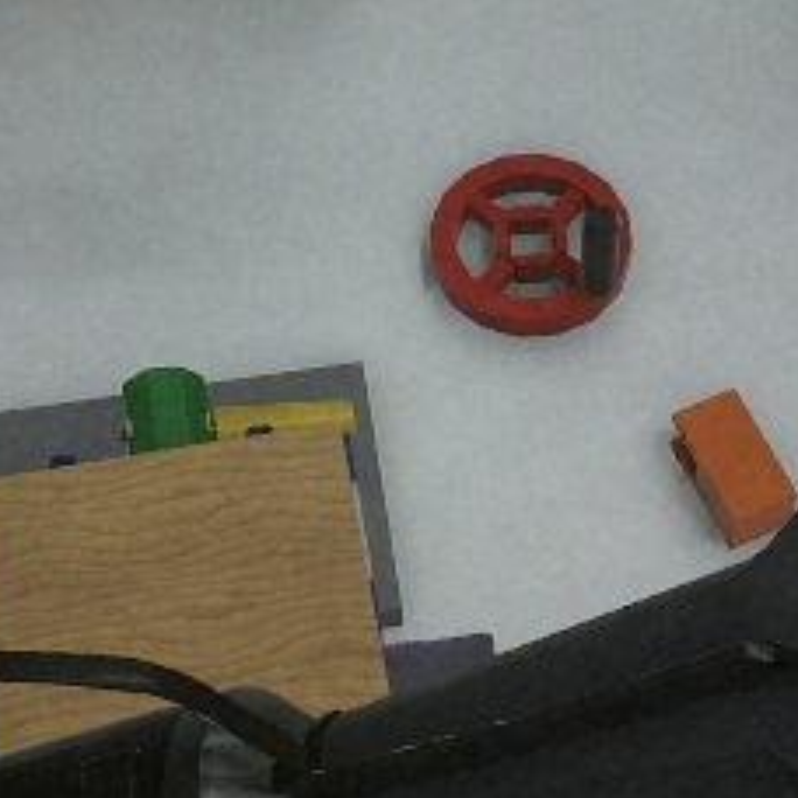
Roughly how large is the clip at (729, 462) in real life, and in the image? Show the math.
Physical size ≈ 5.1 cm
Endpoints: (694, 403), (769, 531)
Apparent size = √((769 - 694)² + (531 - 403)²) = 148 px
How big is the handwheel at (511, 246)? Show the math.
Physical size ≈ 7.3 cm
Endpoints: (430, 246), (632, 246)
Apparent size = 632 - 430 = 202 px
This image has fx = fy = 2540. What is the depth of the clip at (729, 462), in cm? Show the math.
Depth = focal length × physical size / apparent size = 2540 × 5.1 / 148 = 87.5 cm
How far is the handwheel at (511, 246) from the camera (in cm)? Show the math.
Depth = focal length × physical size / apparent size = 2540 × 7.3 / 202 = 91.8 cm
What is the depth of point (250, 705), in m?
0.488
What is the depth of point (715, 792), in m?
0.438
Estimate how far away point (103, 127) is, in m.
0.955
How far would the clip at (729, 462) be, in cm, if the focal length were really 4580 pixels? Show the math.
Depth = focal length × physical size / apparent size = 4580 × 5.1 / 148 = 157.8 cm
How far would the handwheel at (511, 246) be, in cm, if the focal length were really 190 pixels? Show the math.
Depth = focal length × physical size / apparent size = 190 × 7.3 / 202 = 6.9 cm
